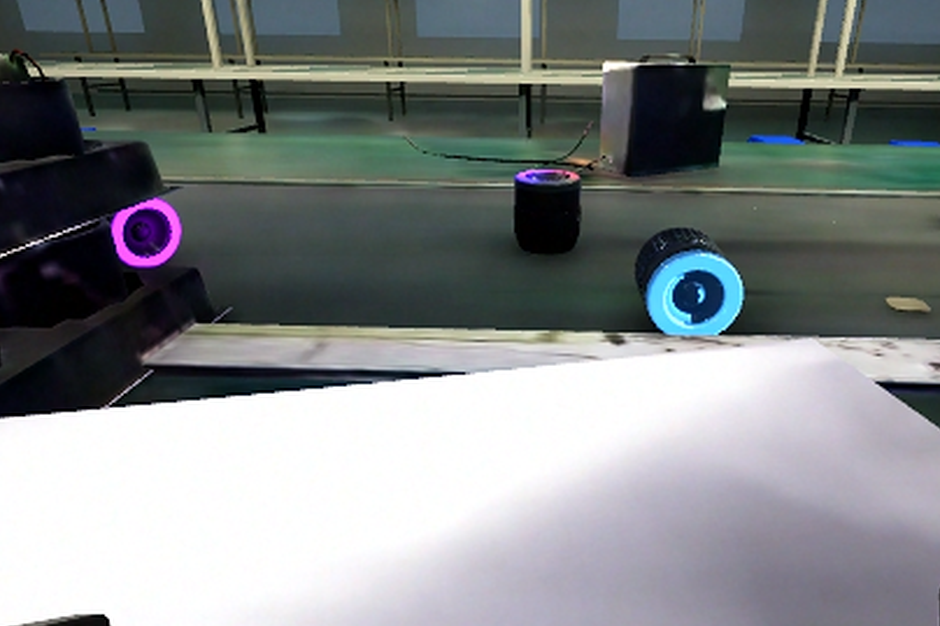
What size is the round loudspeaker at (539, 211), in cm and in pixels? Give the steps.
Real span ≈ 5.8 cm
Endpoints: (514, 211), (581, 211)
Span in pixels = 581 − 514 = 67 px
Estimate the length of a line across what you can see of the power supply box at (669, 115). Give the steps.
Real span ≈ 17.6 cm
Endpoints: (602, 112), (723, 118)
Span in pixels = √((723 − 602)² + (118 − 112)²) = 121 px
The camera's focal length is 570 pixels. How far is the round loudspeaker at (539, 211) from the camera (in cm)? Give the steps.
Depth = focal length × real span / span in pixels = 570 × 5.8 / 67 = 49.3 cm
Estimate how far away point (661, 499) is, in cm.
17.1
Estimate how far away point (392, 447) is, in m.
0.191
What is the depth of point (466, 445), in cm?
19.2
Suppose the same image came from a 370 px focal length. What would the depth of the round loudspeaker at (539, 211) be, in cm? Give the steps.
Depth = focal length × real span / span in pixels = 370 × 5.8 / 67 = 32.0 cm
